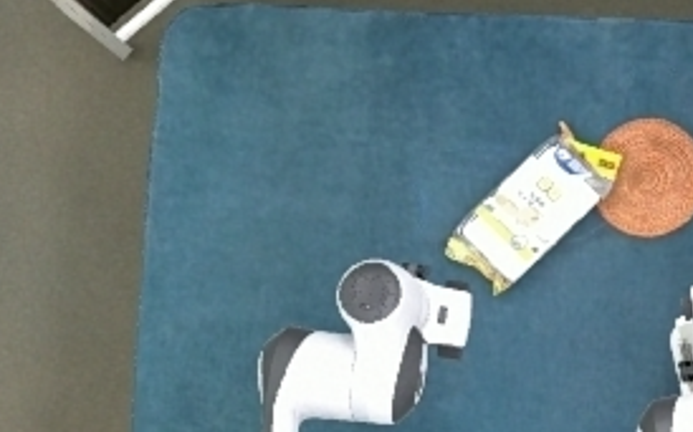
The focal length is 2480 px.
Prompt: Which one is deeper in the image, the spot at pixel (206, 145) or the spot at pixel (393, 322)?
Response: The spot at pixel (206, 145) is further away.

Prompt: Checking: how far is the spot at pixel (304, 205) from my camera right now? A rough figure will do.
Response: Depth: 3.4 meters.

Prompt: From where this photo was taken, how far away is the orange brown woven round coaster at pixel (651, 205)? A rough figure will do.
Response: Close to 3.3 meters.

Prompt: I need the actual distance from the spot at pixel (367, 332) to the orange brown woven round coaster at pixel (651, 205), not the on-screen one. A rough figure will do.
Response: I'd say 0.7 meters.

